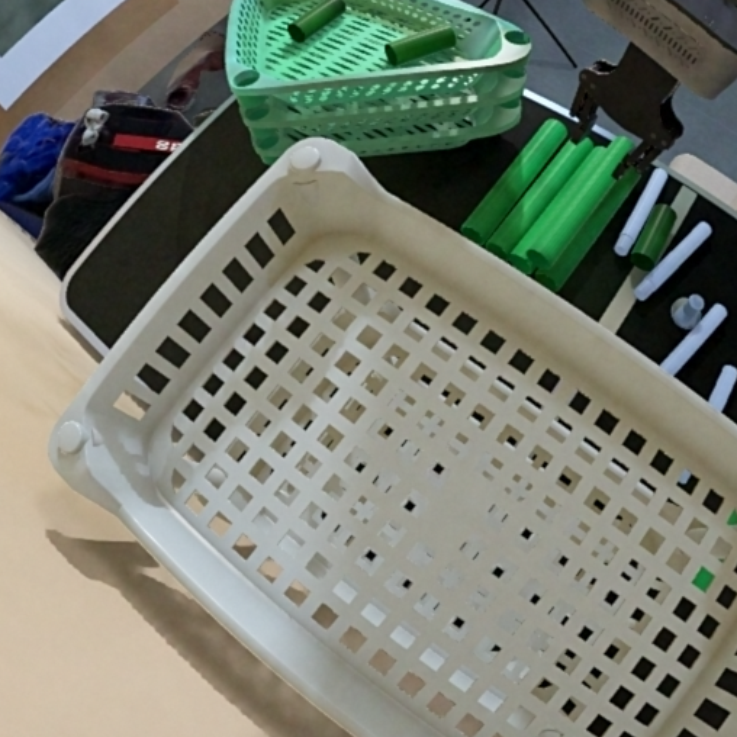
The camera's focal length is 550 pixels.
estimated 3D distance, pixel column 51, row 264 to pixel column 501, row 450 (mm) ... 1293
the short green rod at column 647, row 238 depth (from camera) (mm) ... 536
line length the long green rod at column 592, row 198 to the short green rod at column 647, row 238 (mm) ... 76
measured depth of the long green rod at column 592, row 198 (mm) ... 535
